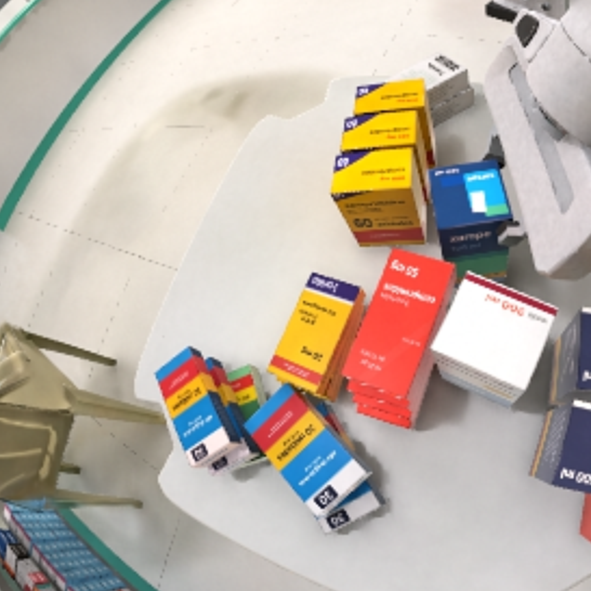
the red medicine box @ [401, 306] or the plastic chair @ [20, 462] nearer to camera
Answer: red medicine box
the spot at [297, 579] or the small yellow box @ [293, 362] nearer to camera
Answer: small yellow box @ [293, 362]
the blue yellow red box @ [338, 470] or the spot at [174, 180] nearer to camera
Answer: blue yellow red box @ [338, 470]
the spot at [514, 438] or the spot at [423, 130] nearer to camera
Answer: spot at [514, 438]
the spot at [440, 193] or the spot at [431, 440] nearer to camera
Answer: spot at [440, 193]
